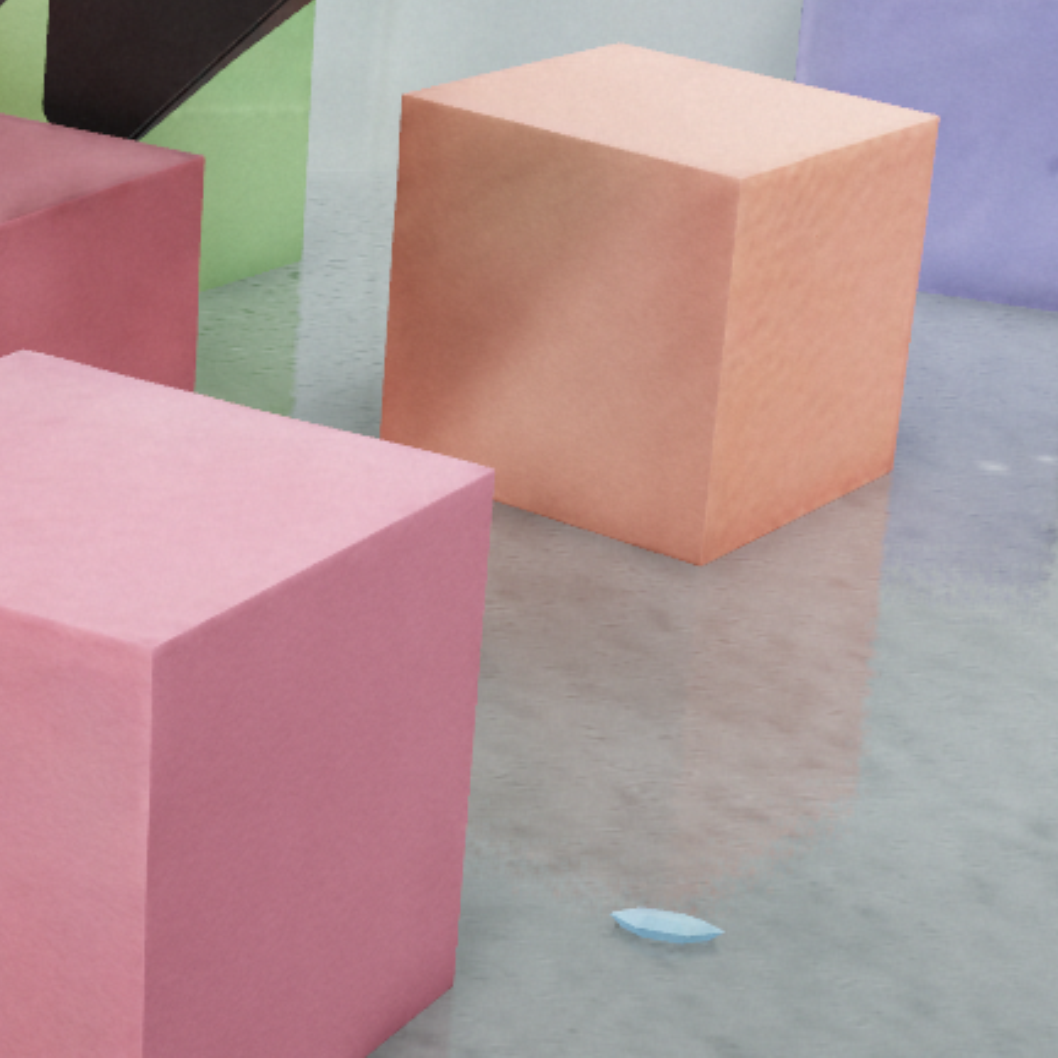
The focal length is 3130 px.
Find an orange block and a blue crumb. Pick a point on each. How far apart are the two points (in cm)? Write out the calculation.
Orange block: pixel (579, 353), depth: about 46.6 cm
Blue crumb: pixel (679, 929), depth: about 35.0 cm
Difference across the image: about 6.9 cm
Depth difference = 46.6 - 35.0 = 11.6 cm
Total distance = sqrt(difference across the image^2 + depth difference^2) = sqrt(6.9^2 + 11.6^2) = 13.5 cm
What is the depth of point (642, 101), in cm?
48.2
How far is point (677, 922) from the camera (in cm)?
35.1
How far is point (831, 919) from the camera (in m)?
0.360
